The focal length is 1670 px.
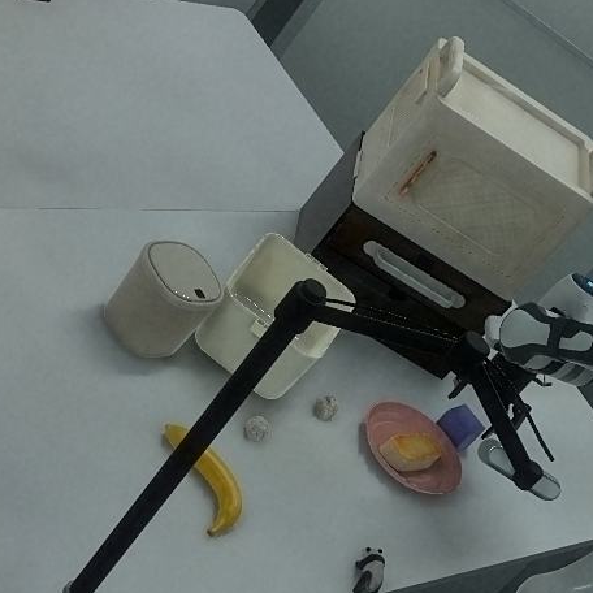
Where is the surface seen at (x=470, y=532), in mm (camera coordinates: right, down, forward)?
(291, 395, 2766)

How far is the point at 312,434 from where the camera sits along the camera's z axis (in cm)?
270.6

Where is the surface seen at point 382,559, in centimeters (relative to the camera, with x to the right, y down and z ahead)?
(13.1, 40.0, 251.1)

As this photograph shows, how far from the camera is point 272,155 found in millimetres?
3261

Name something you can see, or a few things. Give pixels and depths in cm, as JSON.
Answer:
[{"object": "yellow banana", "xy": [228, 506], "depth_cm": 242.2}, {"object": "plate", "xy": [386, 414], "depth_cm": 284.7}, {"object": "beige lidded bin", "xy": [141, 301], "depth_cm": 254.3}, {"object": "cream handled box", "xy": [516, 243], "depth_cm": 286.4}]

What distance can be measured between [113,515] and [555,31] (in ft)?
6.038

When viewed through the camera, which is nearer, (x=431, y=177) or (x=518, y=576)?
(x=431, y=177)

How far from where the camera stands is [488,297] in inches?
115.40

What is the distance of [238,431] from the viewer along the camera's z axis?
260.4cm

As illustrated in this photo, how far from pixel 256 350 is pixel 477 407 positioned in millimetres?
1417

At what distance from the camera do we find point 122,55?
10.506 ft

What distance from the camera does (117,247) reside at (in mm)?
2760

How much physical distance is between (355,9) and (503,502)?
4.435 feet

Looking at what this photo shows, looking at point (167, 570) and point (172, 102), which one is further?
point (172, 102)

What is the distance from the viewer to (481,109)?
2864 mm

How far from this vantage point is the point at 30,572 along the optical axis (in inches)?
84.80

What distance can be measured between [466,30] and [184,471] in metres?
2.150
